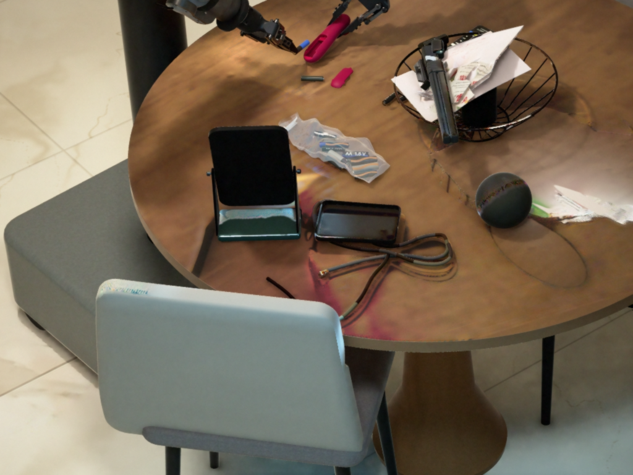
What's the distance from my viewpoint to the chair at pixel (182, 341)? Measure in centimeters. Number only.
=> 443
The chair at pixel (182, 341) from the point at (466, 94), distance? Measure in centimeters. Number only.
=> 73
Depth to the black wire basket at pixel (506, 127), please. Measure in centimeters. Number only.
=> 481
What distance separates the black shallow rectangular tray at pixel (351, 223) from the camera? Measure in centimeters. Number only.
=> 462
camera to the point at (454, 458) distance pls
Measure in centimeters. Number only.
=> 519
